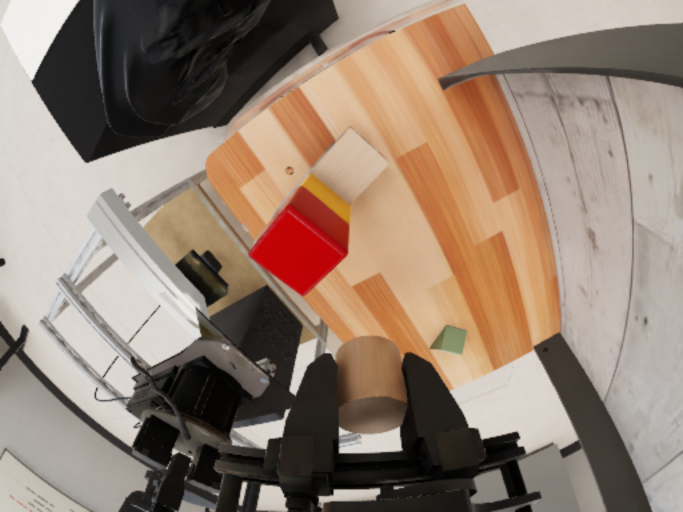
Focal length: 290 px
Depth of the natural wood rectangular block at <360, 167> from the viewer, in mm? About 152 mm.
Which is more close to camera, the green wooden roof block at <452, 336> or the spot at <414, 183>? The spot at <414, 183>.
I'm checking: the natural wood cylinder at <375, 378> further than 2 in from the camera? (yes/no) Yes.
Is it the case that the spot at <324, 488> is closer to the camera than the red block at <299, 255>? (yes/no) Yes.
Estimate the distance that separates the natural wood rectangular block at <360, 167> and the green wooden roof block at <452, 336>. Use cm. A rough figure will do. About 22 cm.
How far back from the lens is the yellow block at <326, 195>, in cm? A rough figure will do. About 14 cm.
